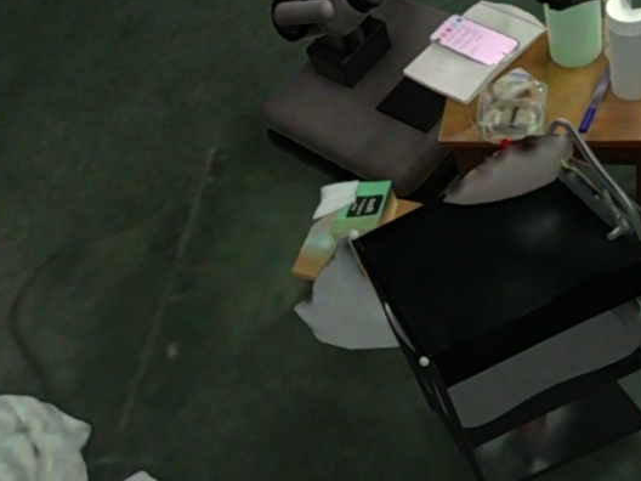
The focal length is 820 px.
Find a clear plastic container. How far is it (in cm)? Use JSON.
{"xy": [515, 114], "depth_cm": 136.3}
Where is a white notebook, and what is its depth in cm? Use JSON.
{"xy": [514, 22], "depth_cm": 150.8}
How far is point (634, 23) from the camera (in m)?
1.196
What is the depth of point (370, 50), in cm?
193.3
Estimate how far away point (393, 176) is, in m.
1.775
